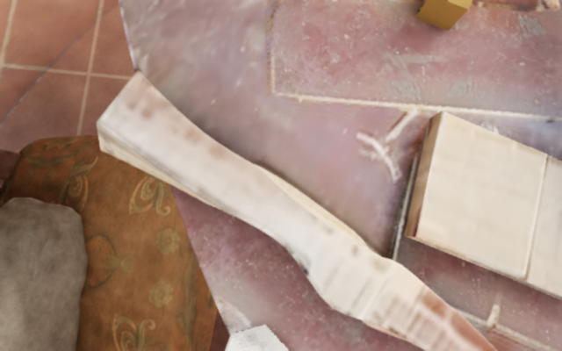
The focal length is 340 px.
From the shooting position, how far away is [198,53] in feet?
0.907

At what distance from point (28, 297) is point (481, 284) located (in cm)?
65.6

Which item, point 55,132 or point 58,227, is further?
point 55,132

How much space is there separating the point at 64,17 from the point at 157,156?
119.3 centimetres

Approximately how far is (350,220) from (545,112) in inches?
7.29

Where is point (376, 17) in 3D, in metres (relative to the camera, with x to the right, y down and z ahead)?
(0.080, -0.133, 0.284)

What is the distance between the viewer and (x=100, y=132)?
239mm

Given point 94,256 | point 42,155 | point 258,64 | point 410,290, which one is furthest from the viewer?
point 42,155

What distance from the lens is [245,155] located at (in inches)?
10.50

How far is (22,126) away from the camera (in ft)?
3.485

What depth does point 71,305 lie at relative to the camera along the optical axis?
2.143ft

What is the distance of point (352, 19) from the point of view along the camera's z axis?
0.283 meters

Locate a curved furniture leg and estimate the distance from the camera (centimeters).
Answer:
(378,288), 22.3 centimeters

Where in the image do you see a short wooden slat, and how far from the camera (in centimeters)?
[503,229], 24.2 centimeters

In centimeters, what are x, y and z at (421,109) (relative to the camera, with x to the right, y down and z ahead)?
(11.5, -5.4, 27.5)

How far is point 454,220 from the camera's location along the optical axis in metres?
0.242

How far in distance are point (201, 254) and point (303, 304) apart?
8.6 cm

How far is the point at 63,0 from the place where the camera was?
3.668 feet

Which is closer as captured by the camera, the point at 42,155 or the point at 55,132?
the point at 42,155
